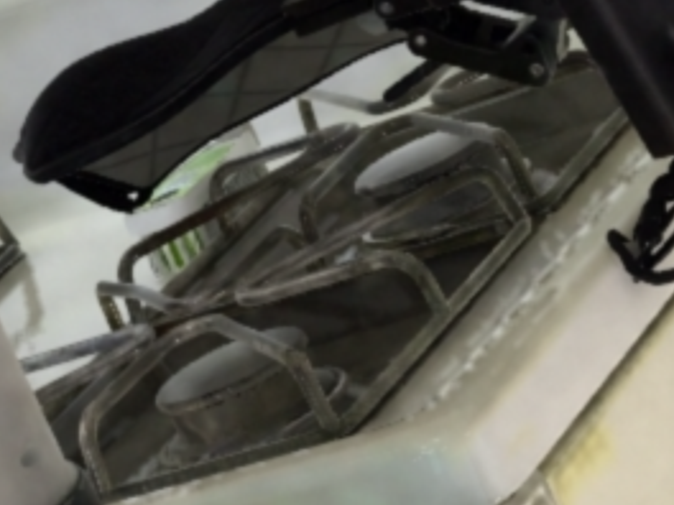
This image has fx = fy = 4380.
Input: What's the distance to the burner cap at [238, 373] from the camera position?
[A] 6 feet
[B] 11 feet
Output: A
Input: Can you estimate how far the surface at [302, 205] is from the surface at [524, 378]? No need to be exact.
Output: 1 foot
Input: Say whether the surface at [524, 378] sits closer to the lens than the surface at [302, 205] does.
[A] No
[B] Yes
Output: B
